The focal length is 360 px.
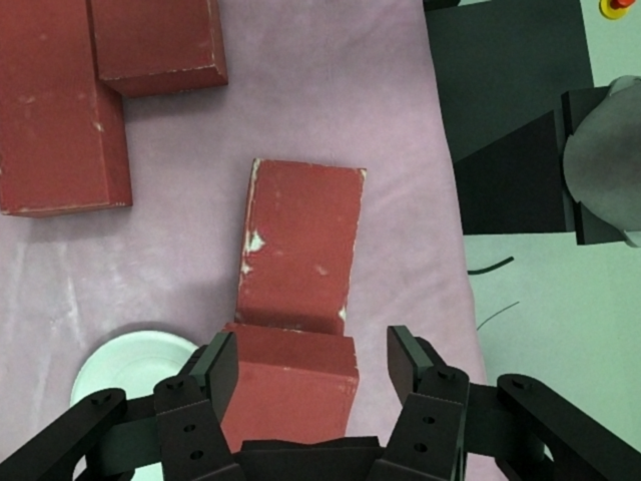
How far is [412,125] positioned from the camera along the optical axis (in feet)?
1.345

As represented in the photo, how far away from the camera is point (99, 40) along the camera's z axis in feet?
1.151

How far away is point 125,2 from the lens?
35.1 centimetres

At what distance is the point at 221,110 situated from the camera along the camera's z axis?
0.406 m

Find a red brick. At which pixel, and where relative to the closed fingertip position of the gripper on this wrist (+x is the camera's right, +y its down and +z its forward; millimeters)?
(298,282), offset (-18, -5, 206)

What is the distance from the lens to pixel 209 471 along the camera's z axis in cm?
6.4

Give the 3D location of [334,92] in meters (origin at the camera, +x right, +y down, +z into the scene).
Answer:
(0.015, -0.168, 0.408)

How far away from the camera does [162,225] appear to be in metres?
0.405

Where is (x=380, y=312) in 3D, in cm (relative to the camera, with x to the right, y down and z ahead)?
(6.7, 8.1, 41.0)

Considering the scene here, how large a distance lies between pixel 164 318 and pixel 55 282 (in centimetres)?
13.3

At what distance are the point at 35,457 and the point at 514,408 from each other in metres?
0.112

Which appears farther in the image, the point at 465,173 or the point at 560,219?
the point at 465,173

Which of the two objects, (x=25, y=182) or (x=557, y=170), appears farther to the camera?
(x=557, y=170)

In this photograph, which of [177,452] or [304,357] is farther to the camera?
[304,357]

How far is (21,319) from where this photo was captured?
40.3 cm

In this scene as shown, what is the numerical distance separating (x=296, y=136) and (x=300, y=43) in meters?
0.106

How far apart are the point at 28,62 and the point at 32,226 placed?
0.175 m

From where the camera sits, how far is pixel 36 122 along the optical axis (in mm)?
350
